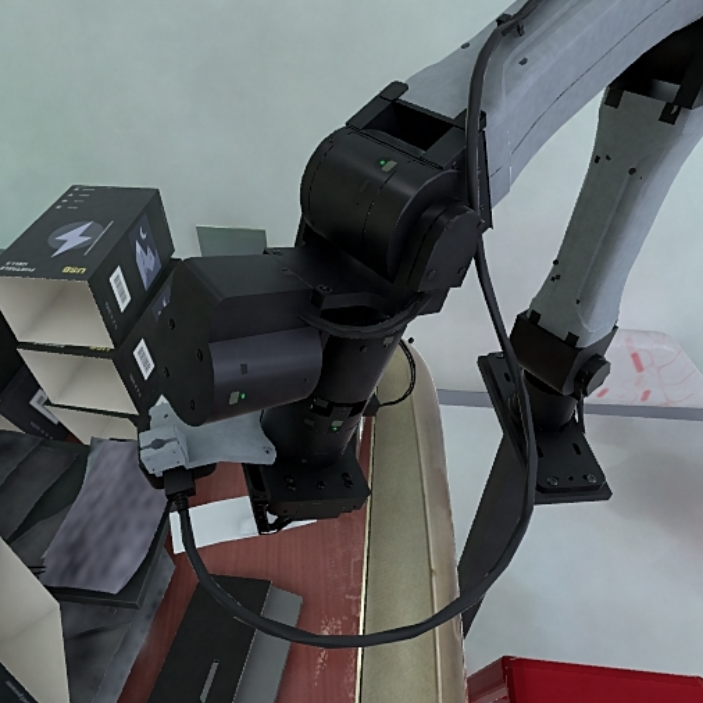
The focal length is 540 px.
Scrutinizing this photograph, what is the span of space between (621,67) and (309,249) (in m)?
0.19

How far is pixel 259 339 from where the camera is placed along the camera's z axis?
23.0cm

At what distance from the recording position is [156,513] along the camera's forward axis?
1.513ft

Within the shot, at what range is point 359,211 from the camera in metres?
0.24

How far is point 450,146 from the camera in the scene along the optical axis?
0.764 feet

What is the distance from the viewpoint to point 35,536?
0.47 m

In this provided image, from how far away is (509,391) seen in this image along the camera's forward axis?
2.072ft

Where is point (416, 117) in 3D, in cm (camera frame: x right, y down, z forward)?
(2.9, -10.8, 25.7)

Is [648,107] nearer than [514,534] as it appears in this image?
No

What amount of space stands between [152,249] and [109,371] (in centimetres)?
14.5

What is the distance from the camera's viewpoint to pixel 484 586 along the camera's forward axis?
0.742 feet

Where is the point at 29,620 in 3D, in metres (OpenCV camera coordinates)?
(-0.249, 0.208, 0.388)

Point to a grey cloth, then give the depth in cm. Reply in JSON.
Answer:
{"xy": [127, 513], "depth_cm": 45.6}

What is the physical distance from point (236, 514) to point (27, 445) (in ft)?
0.90

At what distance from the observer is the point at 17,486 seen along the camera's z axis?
495 mm

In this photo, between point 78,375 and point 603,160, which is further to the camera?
point 78,375

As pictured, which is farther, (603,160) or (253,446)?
(603,160)

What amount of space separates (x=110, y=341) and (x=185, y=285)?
13.19 inches
